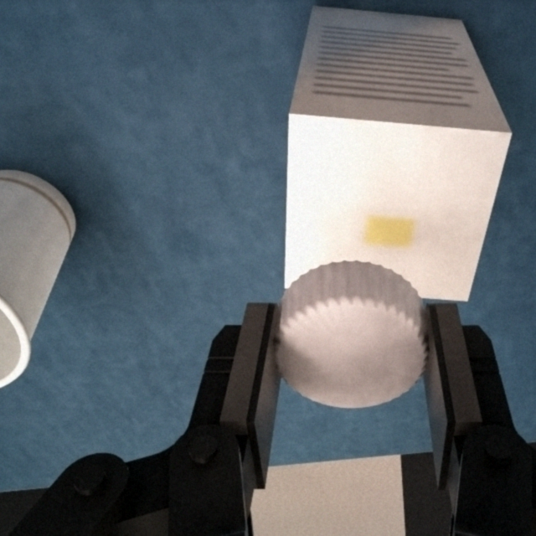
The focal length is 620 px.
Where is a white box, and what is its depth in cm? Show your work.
Pixel: (378, 127)
Endpoints: (288, 145), (503, 162)
Span in the image = sqrt((503 - 288)^2 + (162 - 145)^2) = 216 px
Actual span: about 6.2 cm
Distance from the camera = focal length * actual span / span in the image = 620 * 6.2 / 216 = 17.8 cm
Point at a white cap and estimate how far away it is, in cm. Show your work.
Pixel: (348, 339)
Endpoints: (274, 334), (427, 334)
Span in the image = 427 - 274 = 153 px
Actual span: about 3.4 cm
Distance from the camera = focal length * actual span / span in the image = 620 * 3.4 / 153 = 13.8 cm
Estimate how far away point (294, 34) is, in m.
0.26
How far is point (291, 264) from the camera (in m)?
0.20
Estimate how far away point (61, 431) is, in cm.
42.8
